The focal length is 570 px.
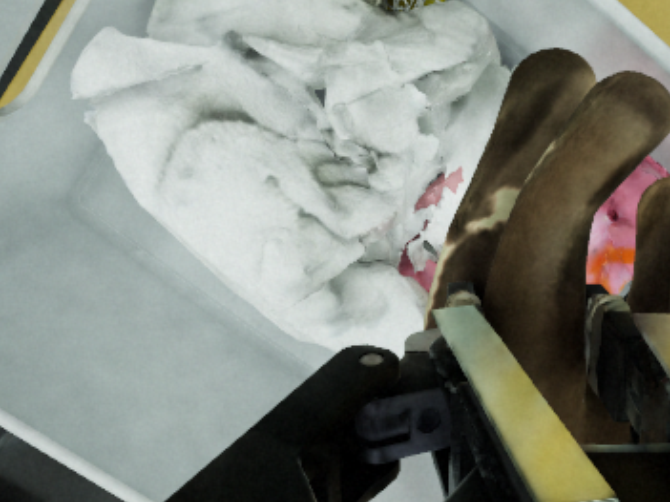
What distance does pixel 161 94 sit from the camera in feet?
0.920

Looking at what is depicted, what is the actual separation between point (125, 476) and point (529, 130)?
0.237 metres

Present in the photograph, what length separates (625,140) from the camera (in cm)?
12.9

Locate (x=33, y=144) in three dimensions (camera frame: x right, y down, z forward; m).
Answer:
(-0.153, -0.057, 0.322)

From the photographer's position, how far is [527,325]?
0.139 m

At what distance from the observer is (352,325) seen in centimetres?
32.5

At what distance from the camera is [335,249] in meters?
0.295

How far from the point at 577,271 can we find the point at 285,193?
179 millimetres

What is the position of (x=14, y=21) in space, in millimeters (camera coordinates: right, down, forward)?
(-125, -92, 245)

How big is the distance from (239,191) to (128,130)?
5.5cm

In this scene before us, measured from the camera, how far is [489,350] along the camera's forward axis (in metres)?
0.101

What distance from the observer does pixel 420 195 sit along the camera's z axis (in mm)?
358

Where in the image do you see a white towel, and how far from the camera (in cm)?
[310, 170], 30.2 cm

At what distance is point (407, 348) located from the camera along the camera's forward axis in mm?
132

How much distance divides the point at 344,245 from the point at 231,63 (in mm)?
108
